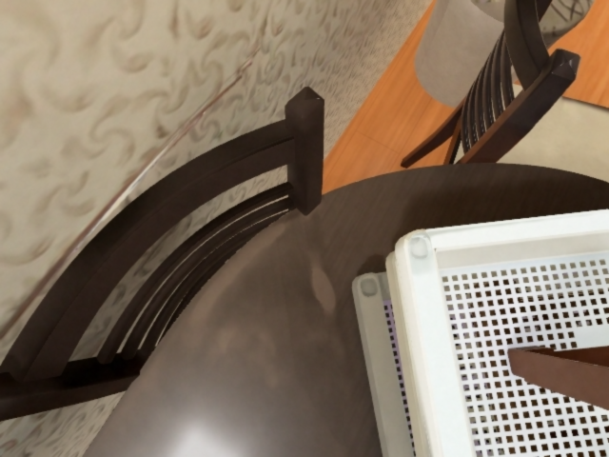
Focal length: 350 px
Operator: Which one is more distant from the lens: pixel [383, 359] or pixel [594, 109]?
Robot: Pixel [594, 109]
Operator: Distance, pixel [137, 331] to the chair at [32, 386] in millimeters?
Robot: Approximately 142 mm
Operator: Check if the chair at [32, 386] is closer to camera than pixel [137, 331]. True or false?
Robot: True
